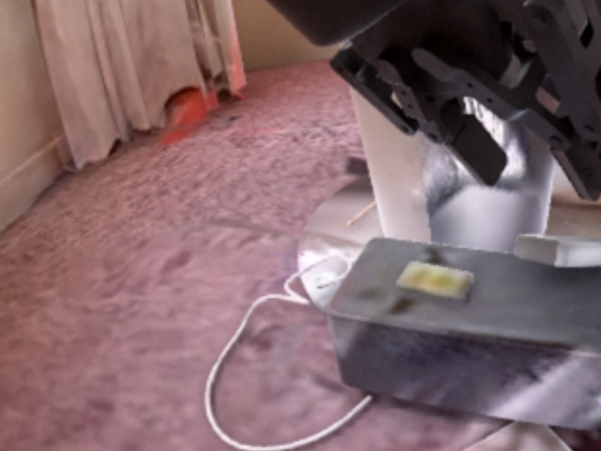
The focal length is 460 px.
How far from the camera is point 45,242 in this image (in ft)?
2.176

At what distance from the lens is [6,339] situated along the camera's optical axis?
45.6cm

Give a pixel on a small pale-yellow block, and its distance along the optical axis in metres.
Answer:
(457, 285), 0.253 metres

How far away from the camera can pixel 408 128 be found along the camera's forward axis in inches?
9.15

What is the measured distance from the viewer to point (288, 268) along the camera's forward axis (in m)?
0.462

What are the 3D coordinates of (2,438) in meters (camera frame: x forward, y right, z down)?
(0.326, -0.273, 0.180)

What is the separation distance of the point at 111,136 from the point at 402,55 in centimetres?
94.9

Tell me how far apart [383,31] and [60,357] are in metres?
0.417

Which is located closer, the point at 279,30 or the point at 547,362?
the point at 547,362

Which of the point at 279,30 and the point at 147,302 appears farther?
the point at 279,30

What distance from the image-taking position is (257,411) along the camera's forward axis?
1.022 ft

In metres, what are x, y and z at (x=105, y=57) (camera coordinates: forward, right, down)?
(0.971, -0.465, -0.382)

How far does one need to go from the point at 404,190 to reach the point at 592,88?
249 millimetres

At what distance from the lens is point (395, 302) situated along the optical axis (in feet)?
0.844

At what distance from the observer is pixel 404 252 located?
0.297 metres

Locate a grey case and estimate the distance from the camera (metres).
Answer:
[435,347], 0.236 metres

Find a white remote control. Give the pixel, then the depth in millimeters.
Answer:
(542, 246), 227 millimeters

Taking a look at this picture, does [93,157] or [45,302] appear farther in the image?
[93,157]

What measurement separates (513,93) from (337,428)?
229 mm

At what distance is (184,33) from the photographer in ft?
3.200
